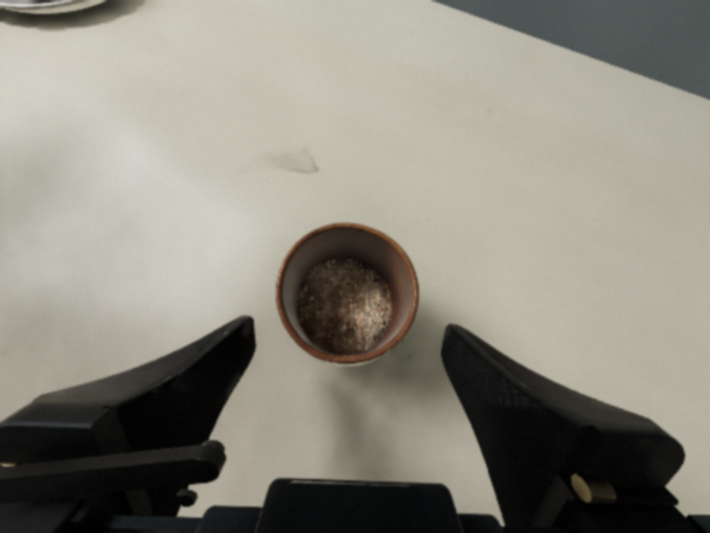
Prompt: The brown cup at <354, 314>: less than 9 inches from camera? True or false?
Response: true

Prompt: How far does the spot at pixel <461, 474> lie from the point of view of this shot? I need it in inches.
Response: 5.8 inches

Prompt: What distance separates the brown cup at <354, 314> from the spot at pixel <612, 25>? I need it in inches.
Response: 29.7 inches

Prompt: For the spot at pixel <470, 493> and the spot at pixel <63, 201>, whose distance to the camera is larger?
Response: the spot at pixel <63, 201>

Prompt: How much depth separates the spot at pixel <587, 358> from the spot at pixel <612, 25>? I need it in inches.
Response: 10.0 inches

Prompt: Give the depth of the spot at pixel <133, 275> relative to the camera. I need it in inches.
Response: 6.8 inches

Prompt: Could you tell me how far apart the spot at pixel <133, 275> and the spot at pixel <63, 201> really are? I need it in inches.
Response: 3.8 inches

